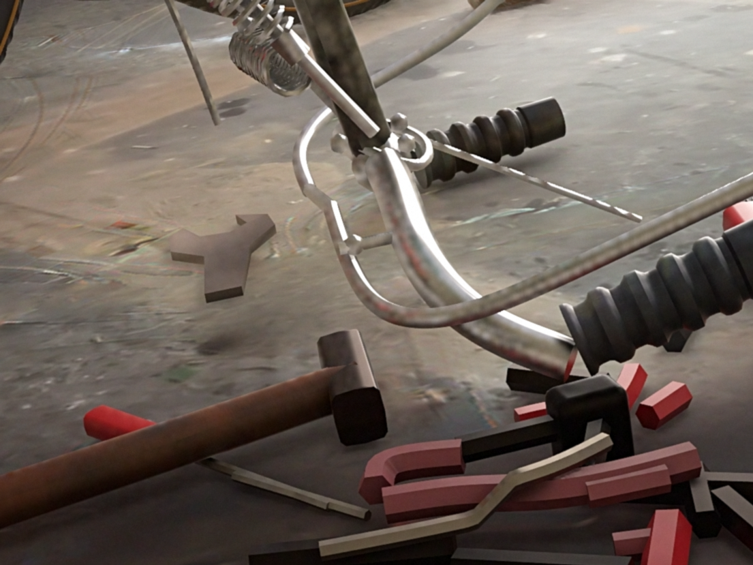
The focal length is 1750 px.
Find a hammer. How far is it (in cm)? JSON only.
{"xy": [21, 491], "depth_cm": 77.0}
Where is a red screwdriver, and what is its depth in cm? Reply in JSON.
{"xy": [221, 467], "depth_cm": 80.0}
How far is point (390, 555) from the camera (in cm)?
69.7
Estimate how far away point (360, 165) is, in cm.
93.2
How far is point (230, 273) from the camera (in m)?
1.047
